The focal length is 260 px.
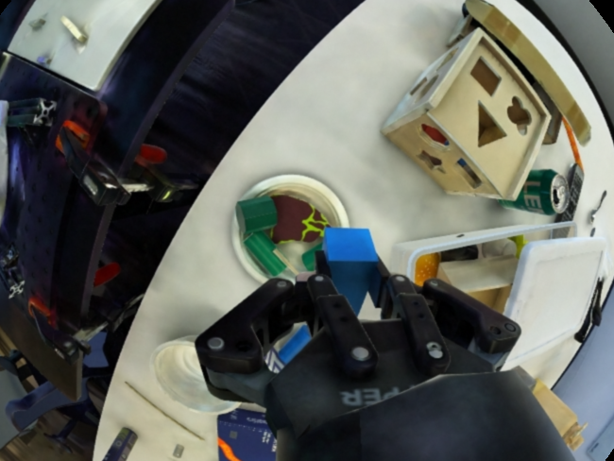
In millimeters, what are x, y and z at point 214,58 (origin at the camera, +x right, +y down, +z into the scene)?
(-413, -794, 952)

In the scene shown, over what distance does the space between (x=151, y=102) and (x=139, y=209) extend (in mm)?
292

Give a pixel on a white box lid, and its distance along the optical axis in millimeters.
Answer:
(548, 270), 239 millimeters

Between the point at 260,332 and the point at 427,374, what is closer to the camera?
the point at 427,374

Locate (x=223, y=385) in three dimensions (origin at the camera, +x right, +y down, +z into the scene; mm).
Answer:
(-29, 54, 76)

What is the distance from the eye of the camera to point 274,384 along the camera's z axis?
0.066 metres

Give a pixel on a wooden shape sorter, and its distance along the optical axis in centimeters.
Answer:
(446, 91), 18.6 centimeters

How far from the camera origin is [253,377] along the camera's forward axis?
74mm

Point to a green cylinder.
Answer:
[273,264]

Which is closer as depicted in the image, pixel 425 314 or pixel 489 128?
pixel 425 314

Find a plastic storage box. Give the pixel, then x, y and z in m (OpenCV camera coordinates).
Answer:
[406, 251], at (0.114, 0.024, 0.280)

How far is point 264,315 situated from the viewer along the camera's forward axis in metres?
0.099

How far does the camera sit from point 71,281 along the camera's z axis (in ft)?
0.640

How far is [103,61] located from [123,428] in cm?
76.0

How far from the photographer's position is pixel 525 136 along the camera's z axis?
0.205 metres

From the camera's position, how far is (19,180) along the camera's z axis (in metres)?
0.158

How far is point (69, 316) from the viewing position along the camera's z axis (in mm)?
203

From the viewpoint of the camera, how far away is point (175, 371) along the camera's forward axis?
1.150 ft

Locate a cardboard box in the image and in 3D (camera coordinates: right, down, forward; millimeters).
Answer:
(540, 72), at (332, -228, 210)

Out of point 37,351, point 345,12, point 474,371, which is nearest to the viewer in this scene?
point 474,371

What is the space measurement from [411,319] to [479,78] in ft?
1.074

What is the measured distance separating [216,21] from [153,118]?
0.341 ft
